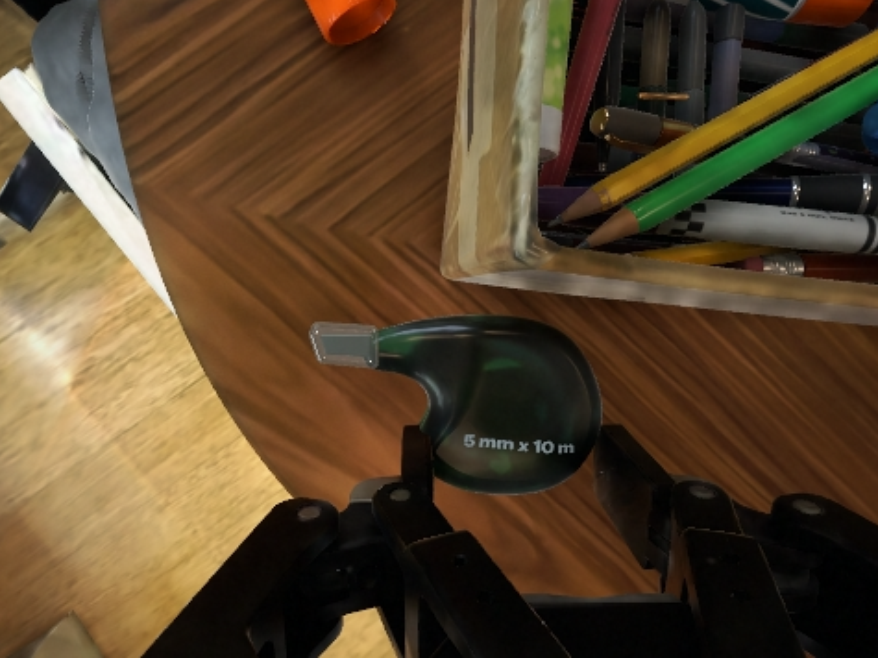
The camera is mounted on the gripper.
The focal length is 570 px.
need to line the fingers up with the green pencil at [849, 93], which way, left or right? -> Right
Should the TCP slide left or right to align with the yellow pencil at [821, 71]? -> Right
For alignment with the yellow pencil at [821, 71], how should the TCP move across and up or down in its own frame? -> Right by 0.087 m, up by 0.107 m
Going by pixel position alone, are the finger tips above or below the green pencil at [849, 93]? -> Below
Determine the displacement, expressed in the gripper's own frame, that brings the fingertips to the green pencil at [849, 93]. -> Right by 0.092 m, up by 0.101 m, forward by 0.010 m
